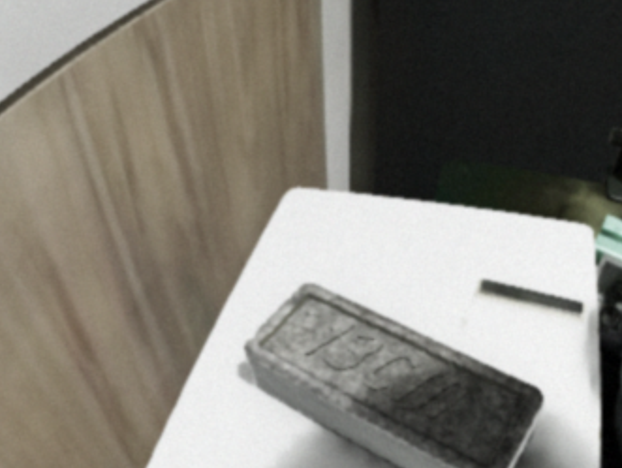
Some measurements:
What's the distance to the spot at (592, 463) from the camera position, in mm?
214 millimetres.
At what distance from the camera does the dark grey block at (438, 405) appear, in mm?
218 millimetres.
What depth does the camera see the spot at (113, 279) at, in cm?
48.3 centimetres.
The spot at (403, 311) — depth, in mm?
293 millimetres.
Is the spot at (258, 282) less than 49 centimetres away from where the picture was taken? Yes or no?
Yes.
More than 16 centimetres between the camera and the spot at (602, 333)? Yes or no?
Yes.
